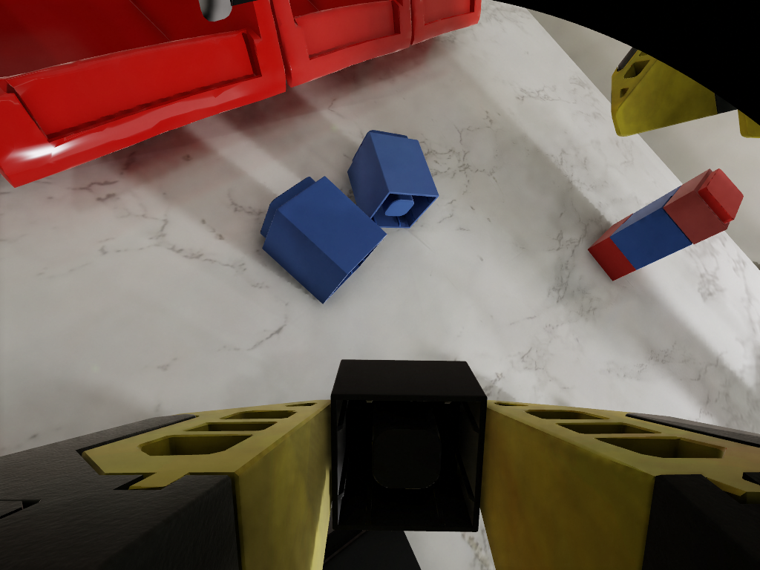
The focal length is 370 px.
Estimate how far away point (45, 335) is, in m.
0.124
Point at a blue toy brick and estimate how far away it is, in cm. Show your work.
Position in the image: (381, 186)
Endpoints: (371, 129), (408, 228)
Span in the image = sqrt((408 - 371)^2 + (228 - 129)^2) = 106 px
Physical span ≈ 5.8 cm
Depth = focal length * physical span / span in the image = 370 * 5.8 / 106 = 20.2 cm
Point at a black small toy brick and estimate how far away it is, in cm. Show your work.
Position in the image: (415, 452)
Endpoints: (331, 444), (483, 446)
Span in the image = sqrt((483 - 331)^2 + (446 - 444)^2) = 152 px
Physical span ≈ 3.1 cm
Depth = focal length * physical span / span in the image = 370 * 3.1 / 152 = 7.5 cm
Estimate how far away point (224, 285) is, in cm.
15.8
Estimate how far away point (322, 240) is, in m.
0.151
